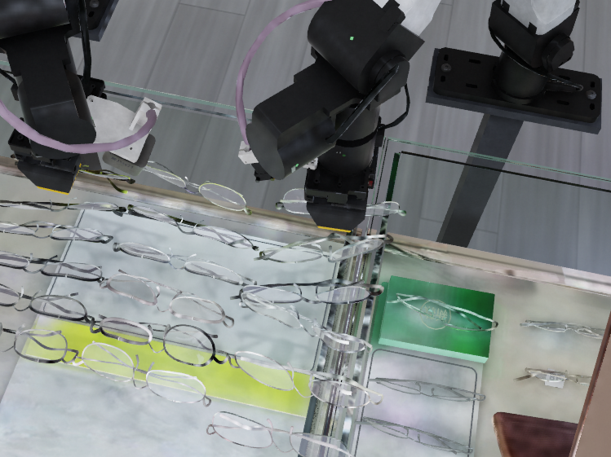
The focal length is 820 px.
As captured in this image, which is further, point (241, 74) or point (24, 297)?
point (24, 297)

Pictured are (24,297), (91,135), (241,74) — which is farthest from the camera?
(24,297)

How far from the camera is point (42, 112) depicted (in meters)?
0.678

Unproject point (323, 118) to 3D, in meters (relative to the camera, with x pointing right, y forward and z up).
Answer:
(0.015, 0.699, 0.094)

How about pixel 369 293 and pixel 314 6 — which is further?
pixel 369 293

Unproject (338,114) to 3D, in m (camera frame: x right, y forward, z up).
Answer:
(0.030, 0.722, 0.101)

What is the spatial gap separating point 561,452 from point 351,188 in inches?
12.61

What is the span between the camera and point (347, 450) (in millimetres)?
755

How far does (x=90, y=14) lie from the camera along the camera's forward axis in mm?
1021

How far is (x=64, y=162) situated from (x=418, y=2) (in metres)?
0.396

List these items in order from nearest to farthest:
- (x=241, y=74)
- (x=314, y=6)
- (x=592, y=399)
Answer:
(x=592, y=399) < (x=314, y=6) < (x=241, y=74)

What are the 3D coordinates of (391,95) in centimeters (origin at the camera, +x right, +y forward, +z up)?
(7.4, 69.8, 11.4)

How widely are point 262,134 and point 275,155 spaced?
0.071 ft

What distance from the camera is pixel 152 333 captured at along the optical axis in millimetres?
799

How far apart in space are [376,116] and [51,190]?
358 mm

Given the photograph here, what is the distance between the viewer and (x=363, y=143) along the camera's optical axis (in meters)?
0.762

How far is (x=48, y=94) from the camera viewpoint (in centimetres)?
68.2

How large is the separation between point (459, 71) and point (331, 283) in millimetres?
330

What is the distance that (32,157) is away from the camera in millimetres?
836

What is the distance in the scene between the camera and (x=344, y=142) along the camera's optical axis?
0.763m

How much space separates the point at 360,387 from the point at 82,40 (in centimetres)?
41.2

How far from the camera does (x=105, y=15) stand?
3.376ft
